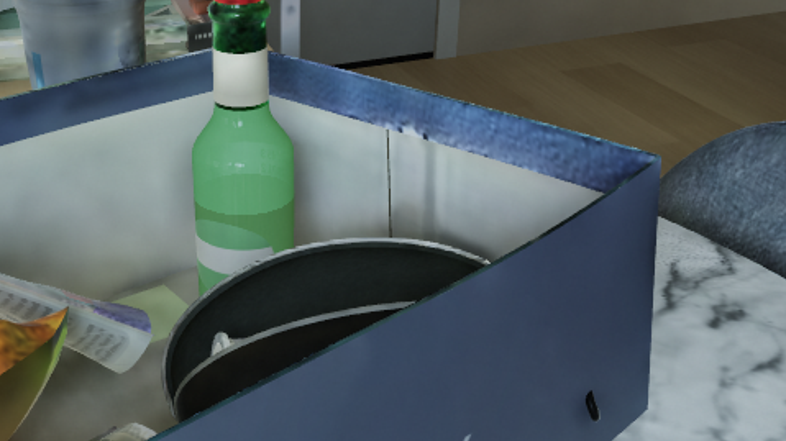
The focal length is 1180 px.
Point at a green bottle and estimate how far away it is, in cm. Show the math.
Location: (253, 156)
Endpoints: (193, 147), (293, 147)
Size in the image = 293 - 193 = 100 px
Real size ≈ 4.6 cm
Depth = focal length * real size / size in the image = 1180 * 4.6 / 100 = 54.3 cm
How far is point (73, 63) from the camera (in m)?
0.74
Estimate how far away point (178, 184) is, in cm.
63.1
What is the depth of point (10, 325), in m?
0.47
